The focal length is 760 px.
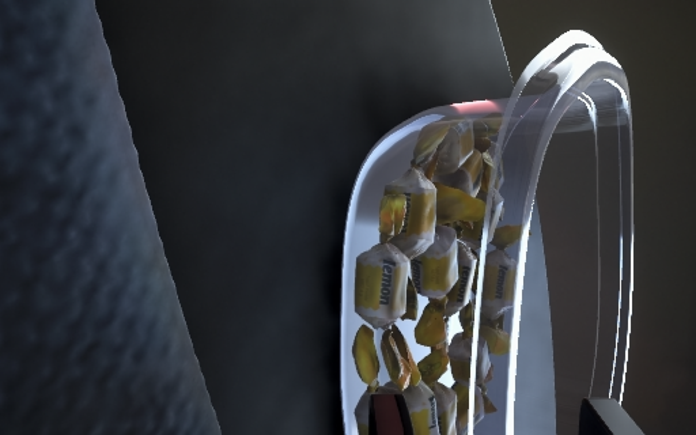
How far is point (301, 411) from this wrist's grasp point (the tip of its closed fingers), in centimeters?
5.3

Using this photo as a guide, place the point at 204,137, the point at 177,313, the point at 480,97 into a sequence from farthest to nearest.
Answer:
the point at 480,97 > the point at 204,137 > the point at 177,313

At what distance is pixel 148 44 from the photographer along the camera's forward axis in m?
0.13

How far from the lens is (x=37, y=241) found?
0.343ft

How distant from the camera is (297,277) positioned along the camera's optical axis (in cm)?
18.8

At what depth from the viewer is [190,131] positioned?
0.15m

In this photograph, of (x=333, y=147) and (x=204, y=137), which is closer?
(x=204, y=137)

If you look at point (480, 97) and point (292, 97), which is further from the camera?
point (480, 97)

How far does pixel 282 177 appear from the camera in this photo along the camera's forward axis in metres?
0.18

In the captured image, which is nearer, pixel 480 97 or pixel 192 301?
pixel 192 301

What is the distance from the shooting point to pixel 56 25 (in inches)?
3.98

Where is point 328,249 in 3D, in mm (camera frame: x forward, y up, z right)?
(201, -8, -5)

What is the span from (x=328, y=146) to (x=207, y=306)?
0.197 ft

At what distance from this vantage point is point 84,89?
10.6 cm

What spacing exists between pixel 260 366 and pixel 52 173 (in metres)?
0.08

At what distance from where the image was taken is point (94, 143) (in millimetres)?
109

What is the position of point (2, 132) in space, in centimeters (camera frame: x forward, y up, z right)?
(9.8, 1.1, -4.4)

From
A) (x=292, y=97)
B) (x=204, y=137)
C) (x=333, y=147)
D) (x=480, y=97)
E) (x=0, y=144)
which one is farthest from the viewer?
(x=480, y=97)

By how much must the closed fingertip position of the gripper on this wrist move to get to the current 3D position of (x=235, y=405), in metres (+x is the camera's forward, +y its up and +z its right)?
(0.005, 0.005, -0.055)

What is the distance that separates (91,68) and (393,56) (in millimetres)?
135

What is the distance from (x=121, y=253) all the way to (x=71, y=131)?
0.83 inches

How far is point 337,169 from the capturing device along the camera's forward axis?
0.20 metres

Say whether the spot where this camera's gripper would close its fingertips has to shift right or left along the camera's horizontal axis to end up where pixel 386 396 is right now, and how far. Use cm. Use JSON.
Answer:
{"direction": "left", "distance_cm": 2.2}

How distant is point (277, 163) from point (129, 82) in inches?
2.01

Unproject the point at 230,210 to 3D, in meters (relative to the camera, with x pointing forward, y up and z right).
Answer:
(0.160, 0.002, -0.025)

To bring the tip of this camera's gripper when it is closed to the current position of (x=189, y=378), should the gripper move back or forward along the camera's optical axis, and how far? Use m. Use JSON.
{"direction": "back", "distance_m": 0.029}

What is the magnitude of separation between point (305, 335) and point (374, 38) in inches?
3.39
